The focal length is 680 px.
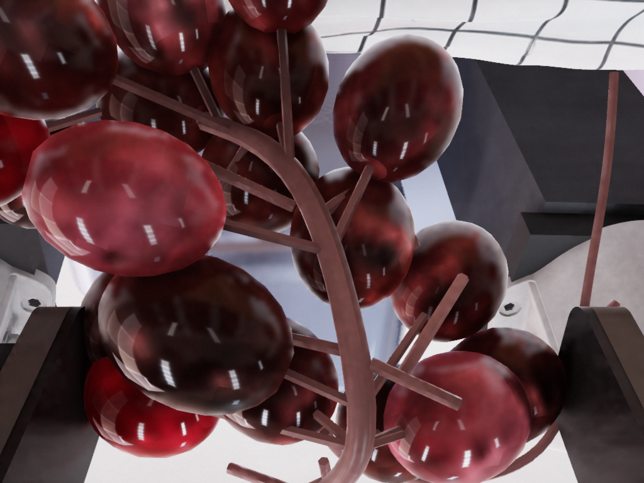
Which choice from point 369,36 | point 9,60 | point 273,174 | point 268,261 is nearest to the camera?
point 9,60

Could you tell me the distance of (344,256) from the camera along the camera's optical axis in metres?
0.084

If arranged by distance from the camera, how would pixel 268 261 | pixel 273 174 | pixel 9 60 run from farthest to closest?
pixel 268 261 → pixel 273 174 → pixel 9 60

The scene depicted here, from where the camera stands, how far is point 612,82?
0.115m

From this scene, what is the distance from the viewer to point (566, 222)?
471 millimetres

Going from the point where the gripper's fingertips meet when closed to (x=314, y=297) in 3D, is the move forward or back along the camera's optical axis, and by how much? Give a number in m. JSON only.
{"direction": "forward", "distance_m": 0.381}

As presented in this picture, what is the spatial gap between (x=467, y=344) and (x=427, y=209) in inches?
32.21

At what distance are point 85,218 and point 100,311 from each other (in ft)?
0.050

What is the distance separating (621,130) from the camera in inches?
21.69

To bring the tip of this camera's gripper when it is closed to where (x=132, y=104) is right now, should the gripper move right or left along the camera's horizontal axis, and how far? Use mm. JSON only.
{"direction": "left", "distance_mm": 28}

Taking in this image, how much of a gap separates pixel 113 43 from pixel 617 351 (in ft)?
0.245

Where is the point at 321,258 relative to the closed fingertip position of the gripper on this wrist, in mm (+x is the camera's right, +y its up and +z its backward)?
(-1, 14, 24)

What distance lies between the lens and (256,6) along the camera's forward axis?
85 mm

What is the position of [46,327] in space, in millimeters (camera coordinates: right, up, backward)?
(-38, -12, -94)

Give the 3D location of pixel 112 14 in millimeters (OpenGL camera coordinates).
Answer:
(-28, 31, -91)

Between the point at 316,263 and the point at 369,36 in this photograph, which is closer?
the point at 316,263

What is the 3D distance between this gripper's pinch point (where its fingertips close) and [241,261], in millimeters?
365

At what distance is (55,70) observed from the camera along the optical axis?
0.073 m

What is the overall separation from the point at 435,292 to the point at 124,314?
0.044 meters

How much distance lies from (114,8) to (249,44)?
0.019 metres

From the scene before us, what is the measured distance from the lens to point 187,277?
75 millimetres

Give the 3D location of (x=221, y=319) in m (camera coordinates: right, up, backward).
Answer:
(-0.011, -0.008, -0.074)

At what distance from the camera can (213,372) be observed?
0.240 feet

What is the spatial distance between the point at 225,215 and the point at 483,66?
1.896ft

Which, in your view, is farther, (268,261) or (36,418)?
(268,261)

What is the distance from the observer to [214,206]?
73 mm

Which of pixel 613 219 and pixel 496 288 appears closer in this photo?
pixel 496 288
